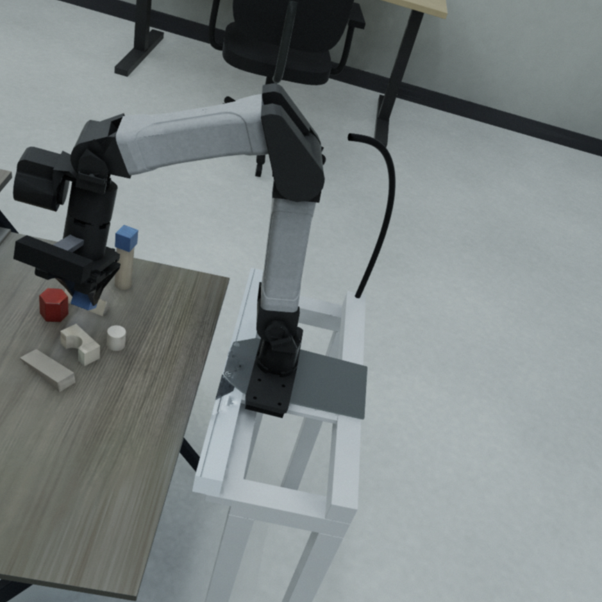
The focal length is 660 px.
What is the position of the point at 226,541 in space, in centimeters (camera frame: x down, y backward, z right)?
(38.0, -103.5, -11.8)

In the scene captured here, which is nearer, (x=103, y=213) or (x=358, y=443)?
(x=103, y=213)

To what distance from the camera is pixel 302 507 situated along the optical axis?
978 mm

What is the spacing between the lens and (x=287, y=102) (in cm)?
83.3

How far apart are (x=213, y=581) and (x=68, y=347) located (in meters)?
0.47

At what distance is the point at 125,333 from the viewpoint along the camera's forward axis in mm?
1062

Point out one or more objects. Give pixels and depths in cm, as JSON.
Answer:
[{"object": "red hexagonal prism", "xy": [49, 308], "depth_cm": 106.8}, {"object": "wooden block", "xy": [69, 338], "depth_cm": 103.8}]

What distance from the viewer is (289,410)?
106.7cm

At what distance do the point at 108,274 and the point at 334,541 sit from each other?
0.53 metres

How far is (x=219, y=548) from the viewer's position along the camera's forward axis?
1.05m

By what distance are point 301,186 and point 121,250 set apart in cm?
42.5

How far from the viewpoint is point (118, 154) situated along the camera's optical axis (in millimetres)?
816

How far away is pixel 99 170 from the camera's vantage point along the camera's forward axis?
0.82 metres

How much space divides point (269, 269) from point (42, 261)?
0.30 m

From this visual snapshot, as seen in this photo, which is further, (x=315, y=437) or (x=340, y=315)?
(x=315, y=437)

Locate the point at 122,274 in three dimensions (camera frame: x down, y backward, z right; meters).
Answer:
(-0.046, -1.160, -0.312)

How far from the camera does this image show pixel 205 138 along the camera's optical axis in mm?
815

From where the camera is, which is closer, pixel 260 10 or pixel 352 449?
pixel 352 449
